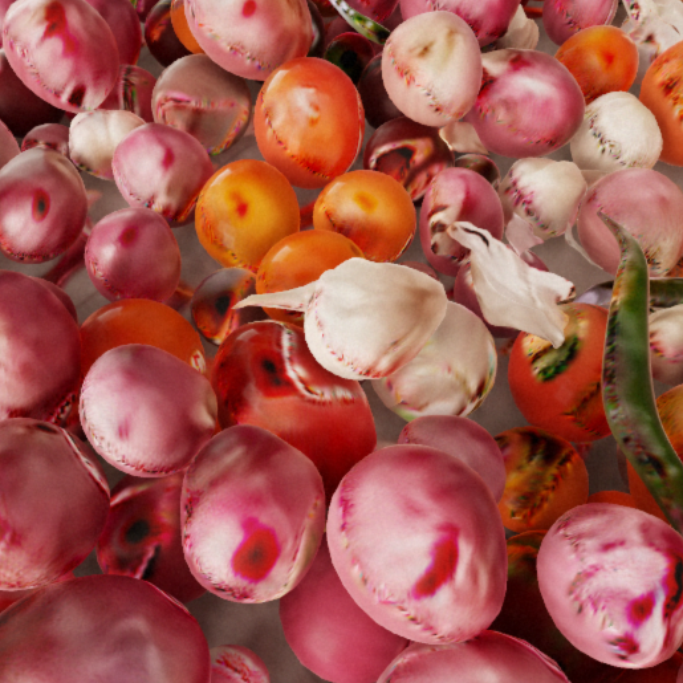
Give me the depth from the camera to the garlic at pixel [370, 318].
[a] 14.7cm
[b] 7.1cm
a
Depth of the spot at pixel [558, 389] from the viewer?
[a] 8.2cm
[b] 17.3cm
b
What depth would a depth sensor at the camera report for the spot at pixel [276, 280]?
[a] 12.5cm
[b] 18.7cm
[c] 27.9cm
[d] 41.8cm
b
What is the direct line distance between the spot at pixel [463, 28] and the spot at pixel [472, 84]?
1.9cm
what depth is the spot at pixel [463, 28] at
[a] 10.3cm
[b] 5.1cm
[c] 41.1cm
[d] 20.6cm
d
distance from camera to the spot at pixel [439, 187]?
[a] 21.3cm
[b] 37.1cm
a
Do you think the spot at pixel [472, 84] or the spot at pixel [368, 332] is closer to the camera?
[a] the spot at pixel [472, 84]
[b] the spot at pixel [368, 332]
b
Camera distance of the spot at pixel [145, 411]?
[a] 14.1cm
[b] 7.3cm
a
